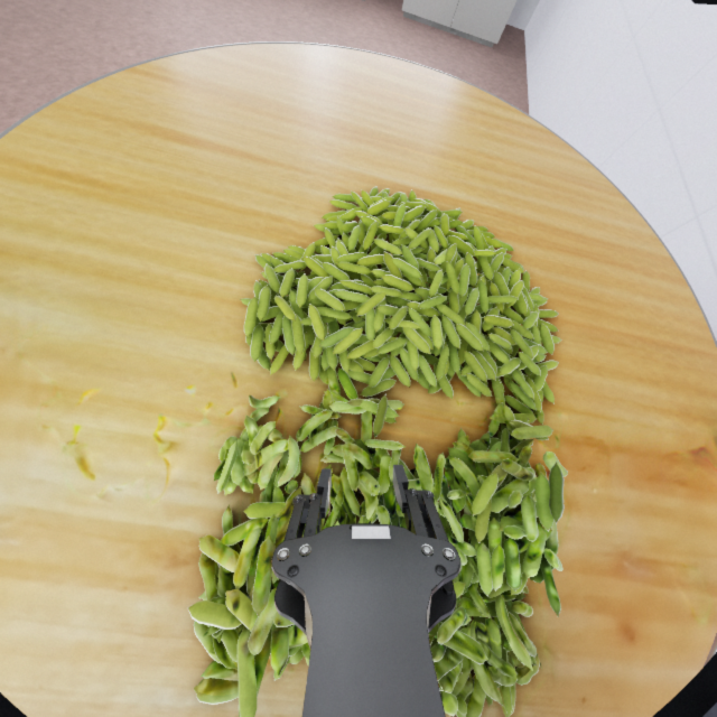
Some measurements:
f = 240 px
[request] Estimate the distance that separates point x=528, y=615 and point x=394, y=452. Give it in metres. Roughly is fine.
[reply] 0.21 m
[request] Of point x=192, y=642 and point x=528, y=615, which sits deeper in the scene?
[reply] point x=528, y=615
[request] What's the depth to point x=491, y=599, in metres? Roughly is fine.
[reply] 0.24 m
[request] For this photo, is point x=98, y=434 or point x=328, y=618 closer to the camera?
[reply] point x=328, y=618
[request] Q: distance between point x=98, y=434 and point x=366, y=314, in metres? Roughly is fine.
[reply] 0.32 m
